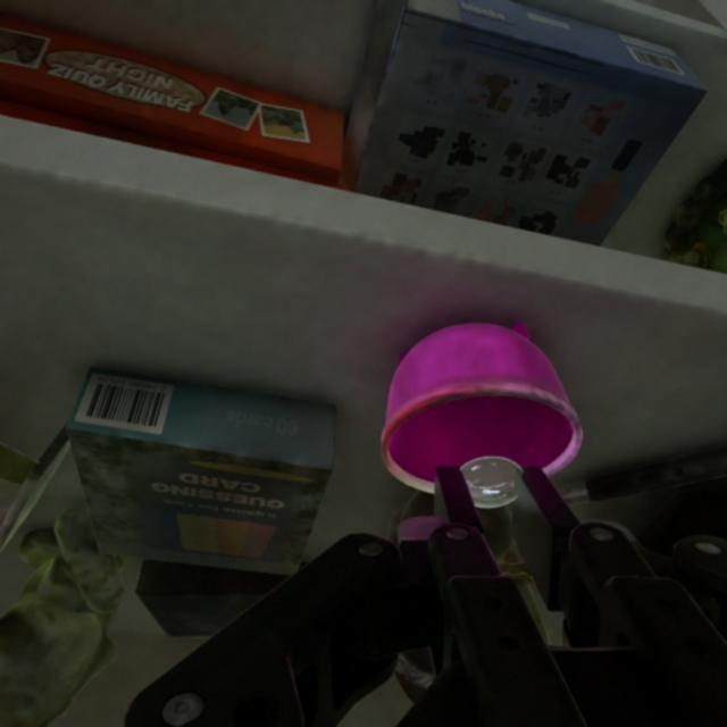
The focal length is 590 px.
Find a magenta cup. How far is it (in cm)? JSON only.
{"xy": [450, 416], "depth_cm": 20.8}
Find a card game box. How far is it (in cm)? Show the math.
Position in the image: (177, 474)
Endpoints: (73, 456), (324, 495)
Size in pixels = sqrt((324 - 73)**2 + (495 - 456)**2) = 254 px
Actual size ~ 8.5 cm
Depth = focal length * actual size / size in pixels = 590 * 8.5 / 254 = 19.7 cm
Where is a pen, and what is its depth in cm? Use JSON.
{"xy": [644, 477], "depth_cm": 24.4}
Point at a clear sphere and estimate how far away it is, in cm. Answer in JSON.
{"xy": [494, 474], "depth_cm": 15.8}
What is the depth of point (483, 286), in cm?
17.4
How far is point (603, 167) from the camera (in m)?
0.394
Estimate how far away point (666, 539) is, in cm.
24.0
